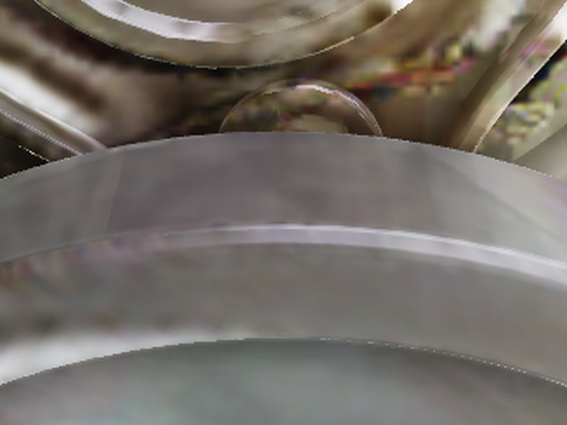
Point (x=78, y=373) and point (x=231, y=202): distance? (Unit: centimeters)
1.8cm

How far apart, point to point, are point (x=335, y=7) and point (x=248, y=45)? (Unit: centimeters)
0.7cm

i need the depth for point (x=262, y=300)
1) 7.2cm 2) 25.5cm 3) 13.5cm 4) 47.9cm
1)

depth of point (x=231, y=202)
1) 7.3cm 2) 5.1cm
1)

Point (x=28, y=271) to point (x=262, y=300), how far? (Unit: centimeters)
1.4cm

